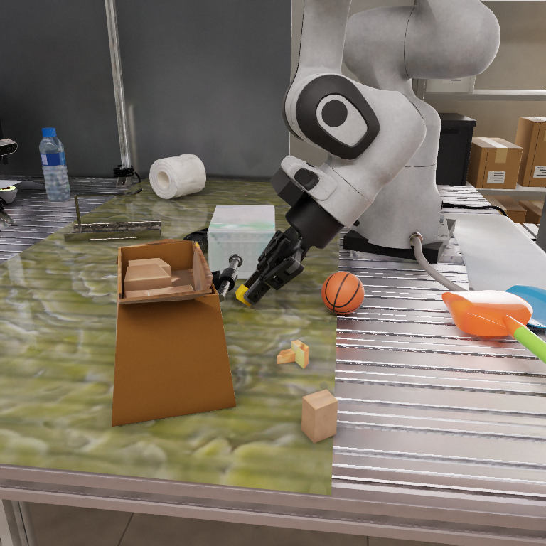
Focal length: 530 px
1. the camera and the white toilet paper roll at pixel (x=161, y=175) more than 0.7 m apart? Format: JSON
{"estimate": true}
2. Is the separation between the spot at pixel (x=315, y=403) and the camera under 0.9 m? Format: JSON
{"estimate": true}
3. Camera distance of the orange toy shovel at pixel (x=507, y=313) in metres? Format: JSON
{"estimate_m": 0.672}
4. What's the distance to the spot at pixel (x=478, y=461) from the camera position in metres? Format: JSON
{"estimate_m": 0.495}
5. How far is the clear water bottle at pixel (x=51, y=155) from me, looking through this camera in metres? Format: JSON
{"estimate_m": 1.304}
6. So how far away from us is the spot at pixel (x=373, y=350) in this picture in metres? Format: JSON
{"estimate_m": 0.676}
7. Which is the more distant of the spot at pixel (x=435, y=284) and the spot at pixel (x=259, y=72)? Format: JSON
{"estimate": "spot at pixel (x=259, y=72)"}
